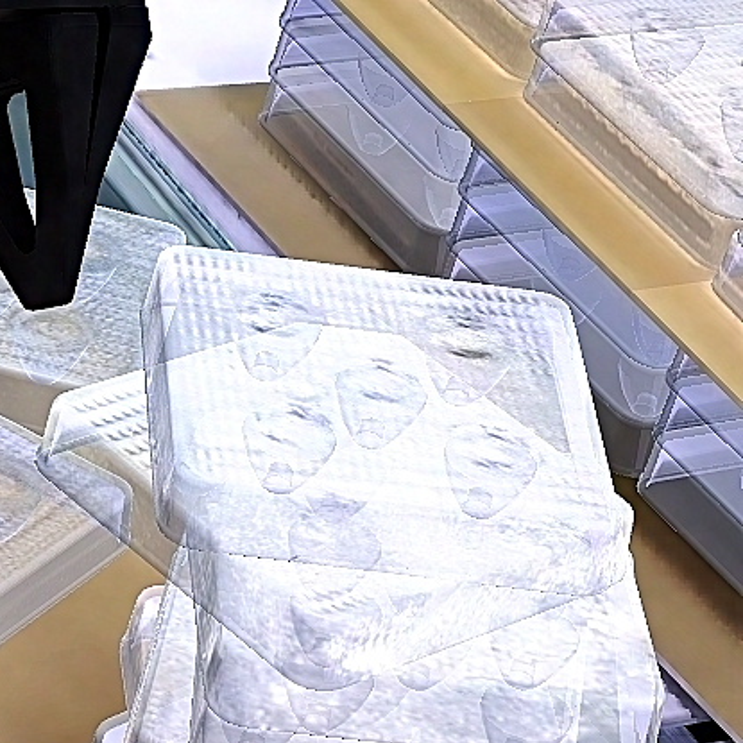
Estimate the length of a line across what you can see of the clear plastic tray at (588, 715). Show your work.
Real span ≈ 10.3 cm
Edges: (209, 708), (655, 658)
Apparent span = √((655 - 209)² + (708 - 658)²) = 449 px
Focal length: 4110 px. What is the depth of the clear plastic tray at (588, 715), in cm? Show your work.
Depth = focal length · real span / apparent span = 4110 · 10.3 / 449 = 94.3 cm
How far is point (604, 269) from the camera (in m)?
1.099
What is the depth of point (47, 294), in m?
1.083
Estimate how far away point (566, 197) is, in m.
1.125
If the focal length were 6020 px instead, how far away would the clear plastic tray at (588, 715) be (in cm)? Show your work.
Depth = focal length · real span / apparent span = 6020 · 10.3 / 449 = 138.1 cm
